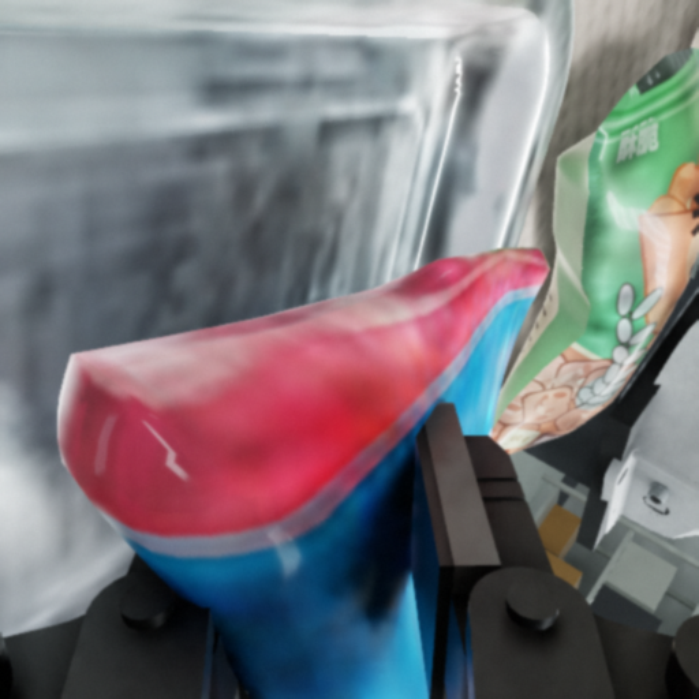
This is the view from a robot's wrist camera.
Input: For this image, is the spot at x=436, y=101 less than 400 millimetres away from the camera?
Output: Yep.
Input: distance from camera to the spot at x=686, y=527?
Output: 609 millimetres.
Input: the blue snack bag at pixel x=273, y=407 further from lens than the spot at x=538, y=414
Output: Nope.
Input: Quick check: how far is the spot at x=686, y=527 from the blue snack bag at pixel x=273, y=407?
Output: 625 millimetres.
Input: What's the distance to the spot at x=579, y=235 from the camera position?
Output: 235 millimetres.
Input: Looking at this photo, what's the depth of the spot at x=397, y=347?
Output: 97 millimetres.
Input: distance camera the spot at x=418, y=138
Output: 165 millimetres.
